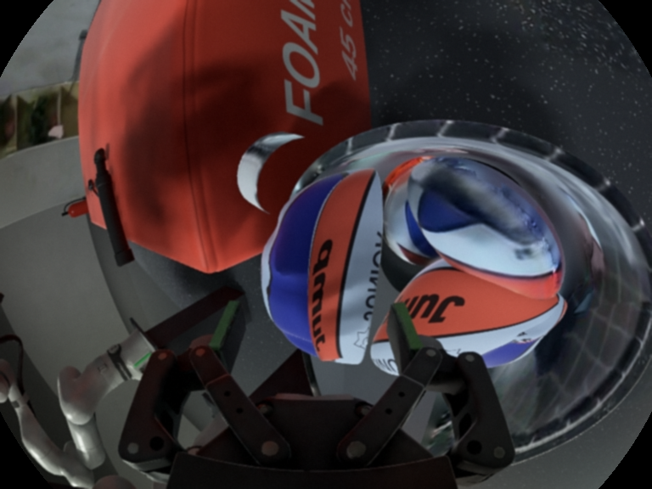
[request] Compute the depth difference, the spot at (164,340) minus the black hand pump at pixel (112,210).
[reply] around 0.348 m
[request] Is the spot at (385,399) less than 0.11 m from the camera? True or false?
[reply] true
[request] Order the spot at (154,97) and the spot at (166,419) by distance to the camera: which is closest?
[reply] the spot at (166,419)
[request] How far apart, point to point, are the black hand pump at pixel (112,210) and the spot at (385,399)?
[reply] around 0.466 m
[request] I'd like to know the distance between the spot at (166,419) and the spot at (457,300).
[reply] around 0.216 m
[request] What's the z-distance of the spot at (457,300) from the camera?
[reply] around 0.190 m
[request] What's the range from the camera to the spot at (163,381)?
[reply] around 0.080 m
